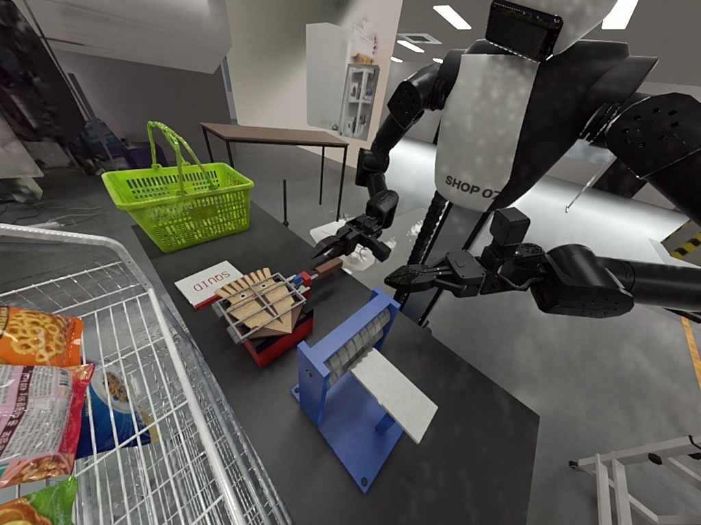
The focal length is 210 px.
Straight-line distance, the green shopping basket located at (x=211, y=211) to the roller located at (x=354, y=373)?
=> It comes to 669 mm.
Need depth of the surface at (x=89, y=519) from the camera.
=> Approximately 428 mm.
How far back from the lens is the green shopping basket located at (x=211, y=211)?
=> Roughly 674 mm.
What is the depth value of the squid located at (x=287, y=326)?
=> It's 413 mm away.
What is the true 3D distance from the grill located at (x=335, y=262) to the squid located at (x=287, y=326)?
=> approx 215 mm
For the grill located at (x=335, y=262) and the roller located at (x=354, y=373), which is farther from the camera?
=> I think the grill.
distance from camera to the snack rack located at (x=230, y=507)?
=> Depth: 293 mm.
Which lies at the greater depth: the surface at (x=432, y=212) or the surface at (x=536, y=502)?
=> The surface at (x=536, y=502) is the farther one.
